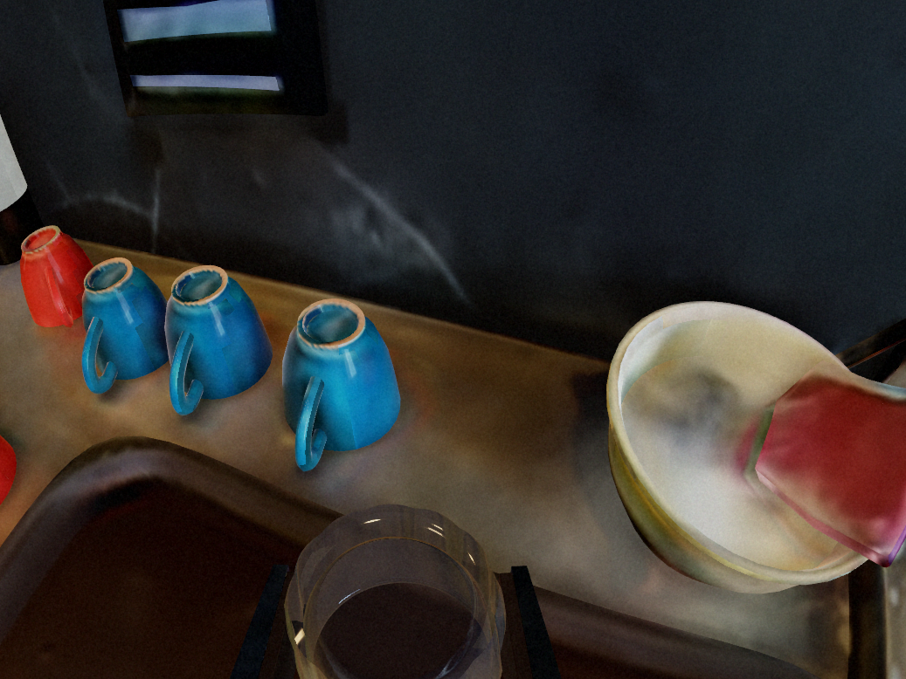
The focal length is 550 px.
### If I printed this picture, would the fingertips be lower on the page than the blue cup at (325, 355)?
yes

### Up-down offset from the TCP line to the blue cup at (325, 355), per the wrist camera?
up: 11 millimetres

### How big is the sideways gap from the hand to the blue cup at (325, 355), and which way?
left: 38 millimetres

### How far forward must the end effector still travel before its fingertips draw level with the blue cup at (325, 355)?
135 millimetres

